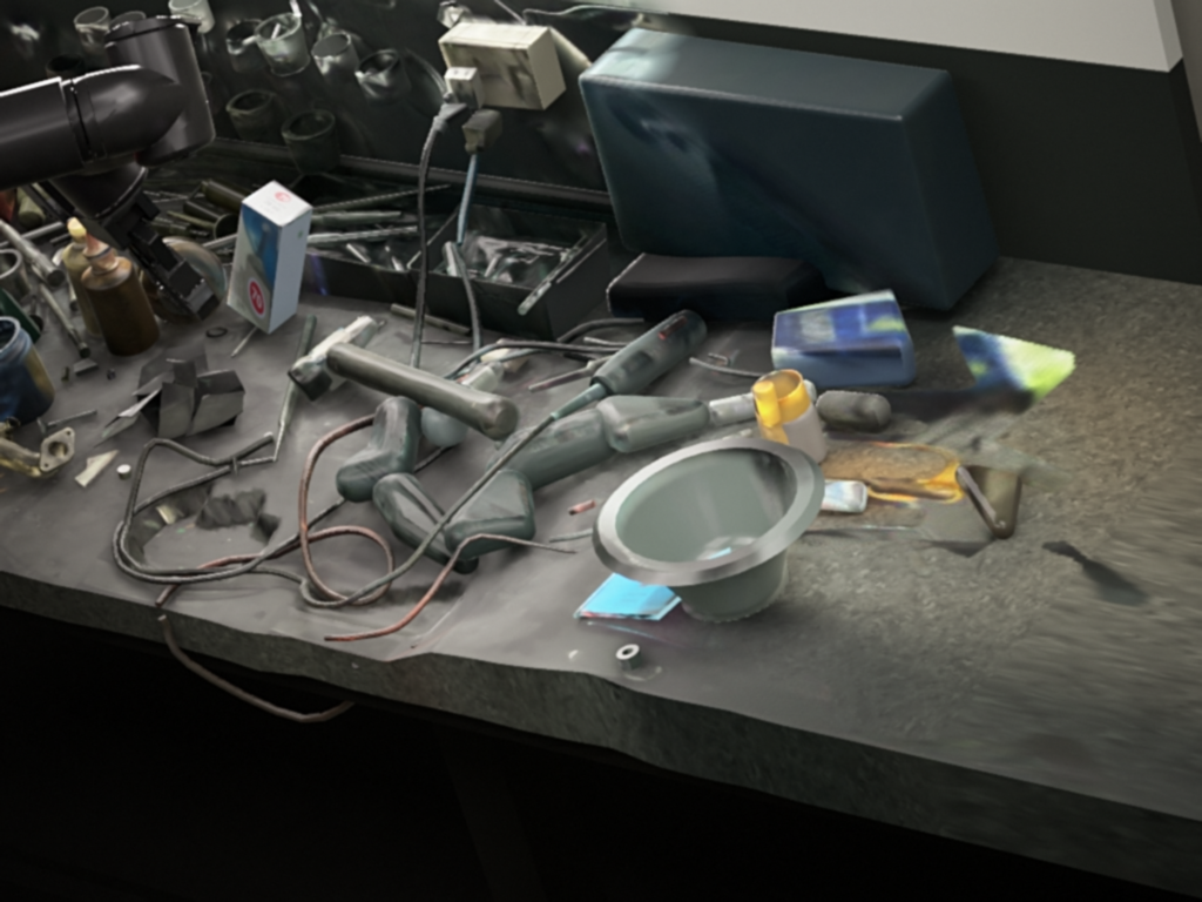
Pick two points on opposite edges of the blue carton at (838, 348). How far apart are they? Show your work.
True span ≈ 13.3 cm
Endpoints: (773, 361), (909, 334)
Apparent span = √((909 - 773)² + (361 - 334)²) = 139 px
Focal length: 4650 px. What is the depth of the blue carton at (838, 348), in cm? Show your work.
Depth = focal length × true span / apparent span = 4650 × 13.3 / 139 = 444.9 cm
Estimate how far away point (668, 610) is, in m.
4.05
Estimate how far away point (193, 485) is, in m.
4.52
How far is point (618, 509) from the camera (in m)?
4.06
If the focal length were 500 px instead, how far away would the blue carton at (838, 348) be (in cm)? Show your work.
Depth = focal length × true span / apparent span = 500 × 13.3 / 139 = 47.8 cm
